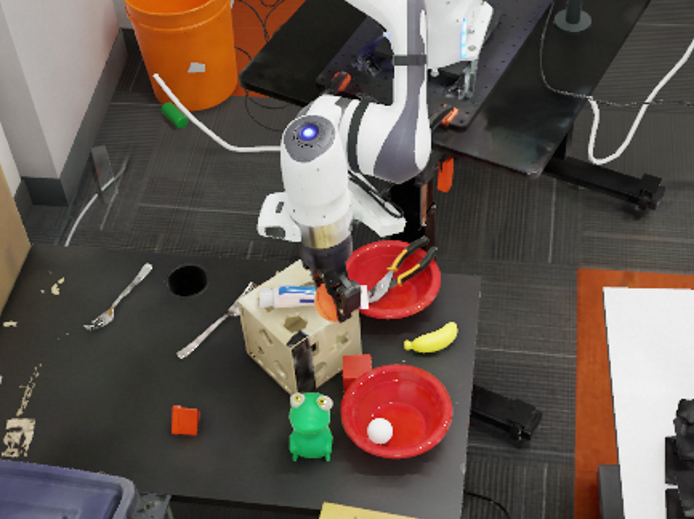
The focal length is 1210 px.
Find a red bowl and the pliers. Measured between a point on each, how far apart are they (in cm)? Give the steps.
Red bowl: at (393, 396), depth ~ 196.8 cm
Pliers: at (383, 284), depth ~ 210.1 cm
Gap across the image ~ 18.3 cm
Depth gap = 210.1 - 196.8 = 13.3 cm
Straight-line distance = sqrt(gap across the image**2 + depth gap**2) = sqrt(18.3**2 + 13.3**2) = 22.6 cm
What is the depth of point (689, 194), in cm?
324.8
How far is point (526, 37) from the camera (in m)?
2.248
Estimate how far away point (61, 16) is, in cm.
323.9
